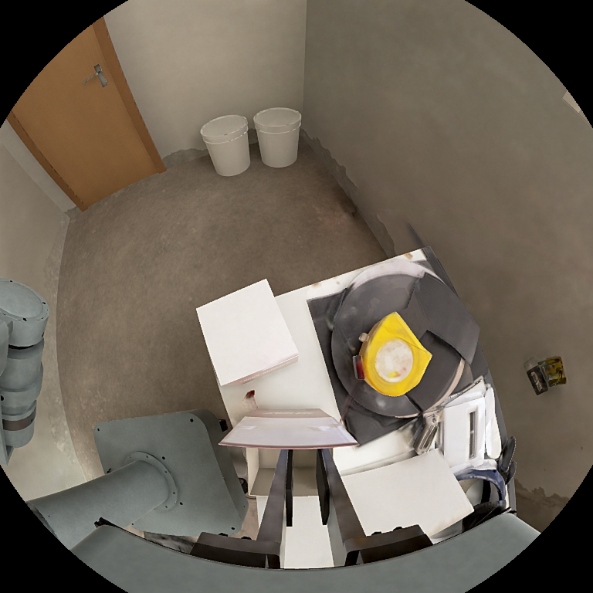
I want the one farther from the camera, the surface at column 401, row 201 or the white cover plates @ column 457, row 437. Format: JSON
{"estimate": "surface at column 401, row 201"}

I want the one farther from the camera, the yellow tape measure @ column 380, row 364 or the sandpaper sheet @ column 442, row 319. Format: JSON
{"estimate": "sandpaper sheet"}

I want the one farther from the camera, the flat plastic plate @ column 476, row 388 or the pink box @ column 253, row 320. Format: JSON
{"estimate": "flat plastic plate"}

